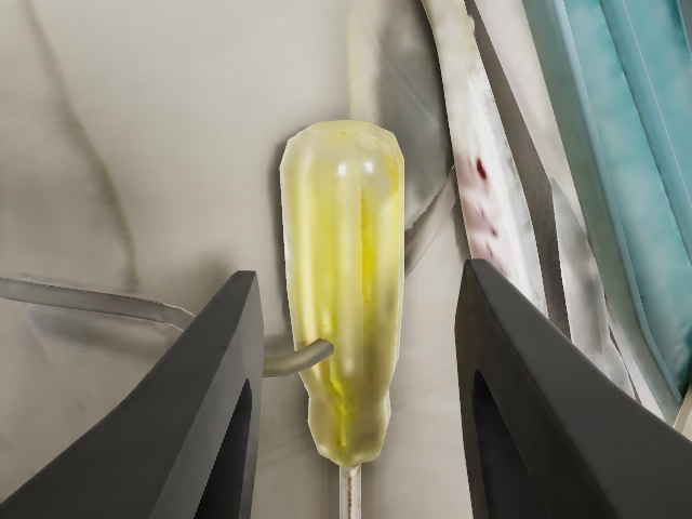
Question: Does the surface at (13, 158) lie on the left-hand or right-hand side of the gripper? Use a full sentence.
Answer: The surface at (13, 158) lies to the gripper's left.

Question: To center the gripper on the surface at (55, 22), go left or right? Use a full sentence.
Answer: From the hand's current position, the surface at (55, 22) is to the left.

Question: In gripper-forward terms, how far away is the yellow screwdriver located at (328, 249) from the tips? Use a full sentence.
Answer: The gripper's remaining advance to be level with the yellow screwdriver located at (328, 249) is 0.4 in.

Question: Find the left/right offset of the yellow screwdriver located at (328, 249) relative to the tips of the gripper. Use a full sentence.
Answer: Centering the tool tip on the yellow screwdriver located at (328, 249) calls for a sideways translation of 0.2 in to the left.

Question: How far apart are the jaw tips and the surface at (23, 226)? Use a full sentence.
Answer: The separation between the fingertips and the surface at (23, 226) measures 2.2 in.

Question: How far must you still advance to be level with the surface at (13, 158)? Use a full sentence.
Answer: Along the gripper's pointing direction, the surface at (13, 158) lies ahead of the fingertips by 0.7 in.

